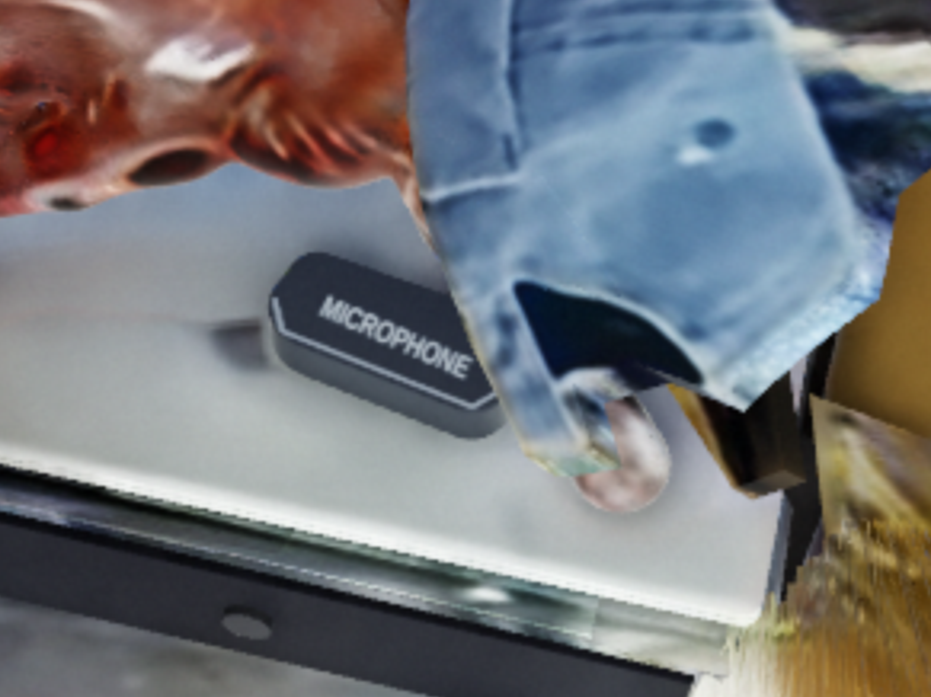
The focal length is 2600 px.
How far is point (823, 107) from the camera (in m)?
0.707
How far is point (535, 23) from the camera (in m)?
0.715
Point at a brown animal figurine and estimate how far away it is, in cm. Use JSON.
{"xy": [139, 36], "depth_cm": 78.2}
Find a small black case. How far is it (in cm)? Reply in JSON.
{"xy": [395, 353], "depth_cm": 87.5}
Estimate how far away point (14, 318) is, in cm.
89.7
